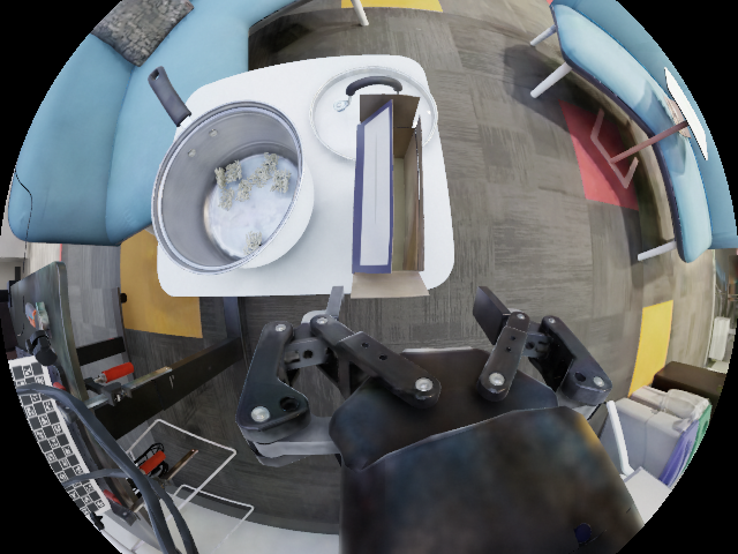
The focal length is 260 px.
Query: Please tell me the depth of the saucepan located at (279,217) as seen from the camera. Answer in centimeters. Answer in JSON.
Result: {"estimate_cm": 28.6}
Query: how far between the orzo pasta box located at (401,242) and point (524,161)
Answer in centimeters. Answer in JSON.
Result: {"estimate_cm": 107.1}
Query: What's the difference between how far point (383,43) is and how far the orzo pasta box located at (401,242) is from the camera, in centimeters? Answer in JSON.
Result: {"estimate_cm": 67.7}
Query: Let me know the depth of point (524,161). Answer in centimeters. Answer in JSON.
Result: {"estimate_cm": 91.0}
